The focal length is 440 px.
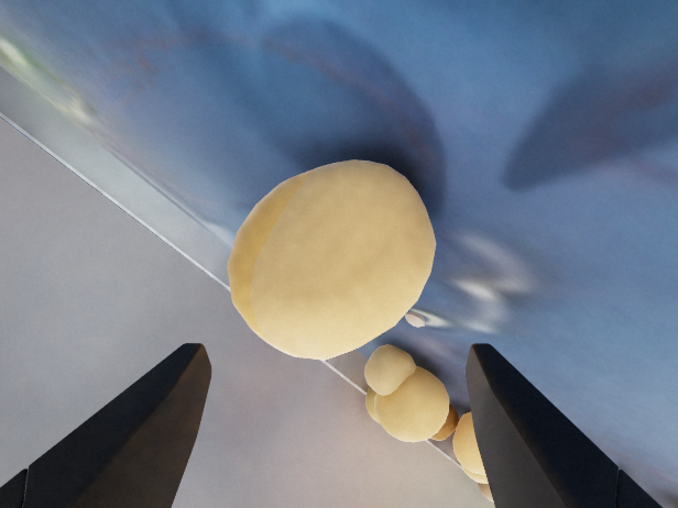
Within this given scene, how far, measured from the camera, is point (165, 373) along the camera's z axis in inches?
3.38

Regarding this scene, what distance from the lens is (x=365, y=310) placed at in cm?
9.3

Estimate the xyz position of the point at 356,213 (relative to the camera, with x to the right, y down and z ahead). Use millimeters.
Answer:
(4, -8, 92)

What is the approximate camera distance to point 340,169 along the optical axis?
3.89 inches

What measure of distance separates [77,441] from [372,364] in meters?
0.15

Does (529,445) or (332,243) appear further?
(332,243)

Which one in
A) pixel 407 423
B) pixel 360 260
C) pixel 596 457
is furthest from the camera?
pixel 407 423

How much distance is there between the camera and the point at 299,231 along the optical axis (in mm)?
93

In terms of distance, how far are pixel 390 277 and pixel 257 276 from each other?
0.03 m

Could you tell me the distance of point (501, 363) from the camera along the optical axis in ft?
0.28

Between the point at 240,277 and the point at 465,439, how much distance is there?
18.0 centimetres

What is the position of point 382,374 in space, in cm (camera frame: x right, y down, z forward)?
(2.0, 5.6, 20.6)

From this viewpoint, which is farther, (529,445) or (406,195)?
(406,195)

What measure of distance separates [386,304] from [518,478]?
40mm

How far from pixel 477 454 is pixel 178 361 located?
0.18 metres

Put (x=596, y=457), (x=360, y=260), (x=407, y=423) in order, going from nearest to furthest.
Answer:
(x=596, y=457), (x=360, y=260), (x=407, y=423)

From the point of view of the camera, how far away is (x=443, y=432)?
240 mm

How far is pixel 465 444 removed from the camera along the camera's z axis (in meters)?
0.23

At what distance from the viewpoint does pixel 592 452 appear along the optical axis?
6.3 cm

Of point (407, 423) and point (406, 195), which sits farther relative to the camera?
point (407, 423)

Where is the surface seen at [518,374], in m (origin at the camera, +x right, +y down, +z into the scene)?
(0.034, 0.023, 0.082)

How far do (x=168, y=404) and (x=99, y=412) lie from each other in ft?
0.04

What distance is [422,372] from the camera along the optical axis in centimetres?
21.0
